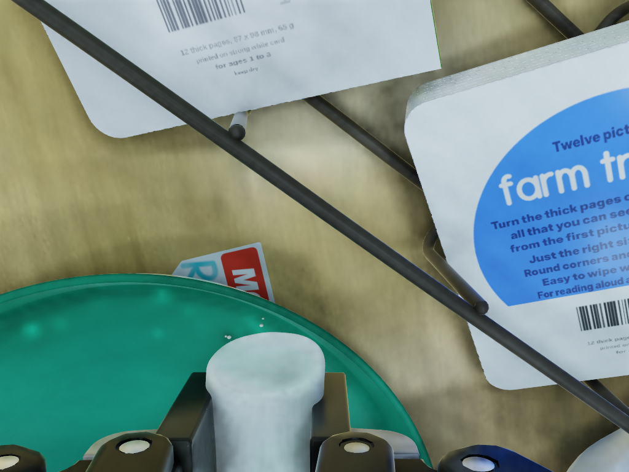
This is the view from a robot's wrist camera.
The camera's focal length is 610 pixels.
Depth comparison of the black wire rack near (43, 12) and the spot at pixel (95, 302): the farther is the spot at pixel (95, 302).
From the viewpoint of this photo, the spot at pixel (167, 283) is 0.158 metres away.
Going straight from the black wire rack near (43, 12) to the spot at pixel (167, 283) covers 0.072 metres.
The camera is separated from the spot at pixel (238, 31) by 0.139 metres.
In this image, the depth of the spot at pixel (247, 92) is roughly 0.147 metres.
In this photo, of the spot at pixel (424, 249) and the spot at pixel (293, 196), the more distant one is the spot at pixel (424, 249).
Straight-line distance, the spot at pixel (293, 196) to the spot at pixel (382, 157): 0.058 metres.
